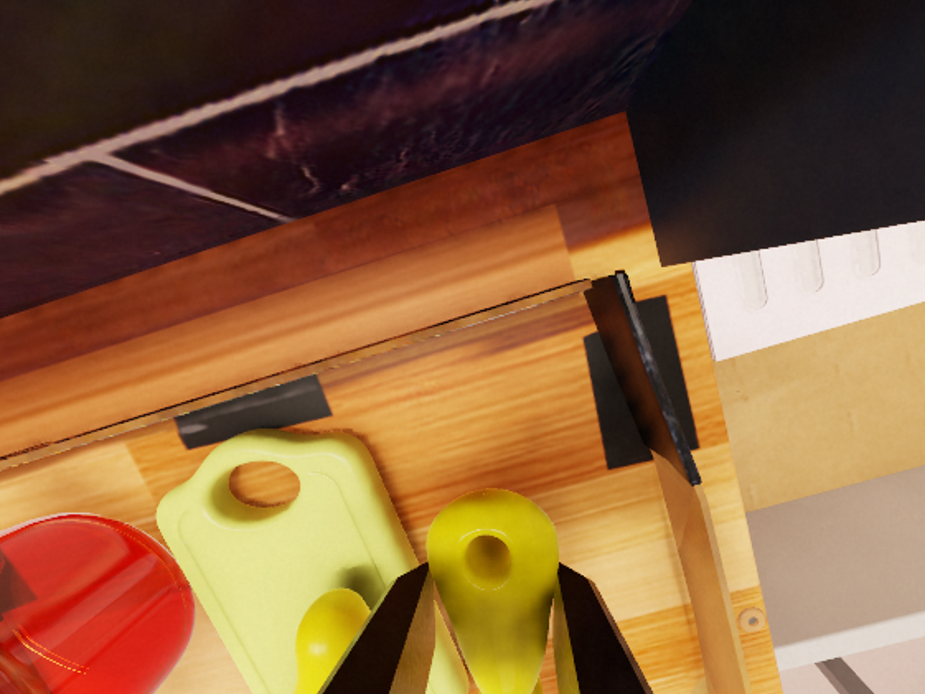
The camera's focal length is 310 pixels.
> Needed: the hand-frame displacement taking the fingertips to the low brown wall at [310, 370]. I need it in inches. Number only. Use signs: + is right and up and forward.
[-2.1, +2.3, +0.7]
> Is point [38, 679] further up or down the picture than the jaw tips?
down
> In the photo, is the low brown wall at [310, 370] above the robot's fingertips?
yes
